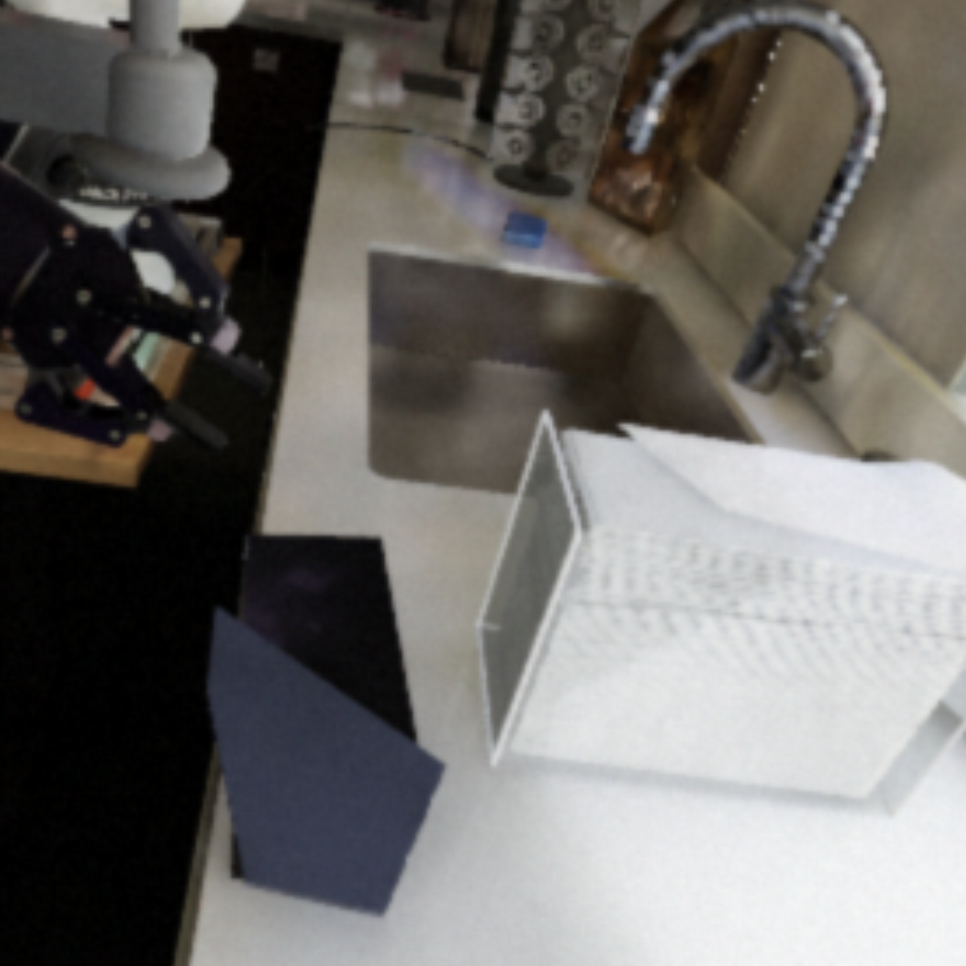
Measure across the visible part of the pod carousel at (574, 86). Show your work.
Actual span ≈ 18.7 cm
Opposite edges: (504, 71), (615, 96)
Span in pixels = √((615 - 504)² + (96 - 71)²) = 114 px
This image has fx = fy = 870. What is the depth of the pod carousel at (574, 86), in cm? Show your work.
Depth = focal length · actual span / span in pixels = 870 · 18.7 / 114 = 142.7 cm
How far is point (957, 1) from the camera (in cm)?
88.2
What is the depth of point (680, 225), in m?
1.444
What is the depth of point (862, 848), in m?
0.497
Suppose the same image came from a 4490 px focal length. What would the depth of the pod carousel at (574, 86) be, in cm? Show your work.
Depth = focal length · actual span / span in pixels = 4490 · 18.7 / 114 = 736.5 cm
